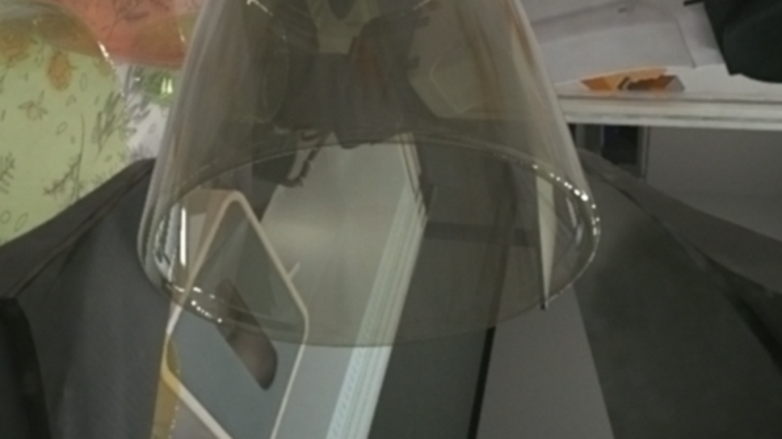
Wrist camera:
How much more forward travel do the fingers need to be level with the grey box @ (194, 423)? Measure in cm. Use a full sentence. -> Measured along the approach axis, the fingertips are short of the grey box @ (194, 423) by 5.1 cm.
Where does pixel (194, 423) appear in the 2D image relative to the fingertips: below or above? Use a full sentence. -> Pixel (194, 423) appears below the fingertips in the 2D image.
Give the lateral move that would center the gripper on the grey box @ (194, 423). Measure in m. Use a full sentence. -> To line the gripper up with the grey box @ (194, 423), it needs to move 0.099 m to the left.
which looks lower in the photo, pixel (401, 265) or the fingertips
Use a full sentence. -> Pixel (401, 265) is lower in the photo.
